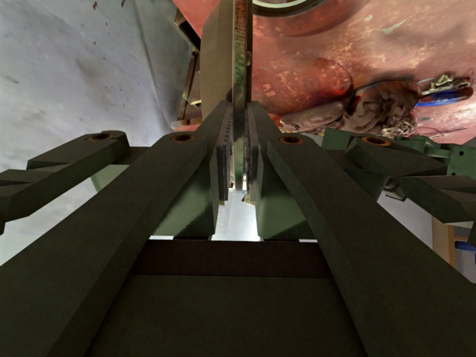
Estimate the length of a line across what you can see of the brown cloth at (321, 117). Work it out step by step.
Actual size ≈ 15.6 cm
Opposite edges: (284, 128), (343, 112)
Size in the image = sqrt((343 - 284)^2 + (128 - 112)^2) = 61 px
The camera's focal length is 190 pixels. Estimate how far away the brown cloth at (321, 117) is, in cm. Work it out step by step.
Depth = focal length * actual size / size in the image = 190 * 15.6 / 61 = 48.6 cm
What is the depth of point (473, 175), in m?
0.204
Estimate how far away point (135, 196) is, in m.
0.027
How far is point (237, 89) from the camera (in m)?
0.102
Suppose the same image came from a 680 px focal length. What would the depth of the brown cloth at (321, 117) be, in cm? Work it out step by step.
Depth = focal length * actual size / size in the image = 680 * 15.6 / 61 = 173.9 cm
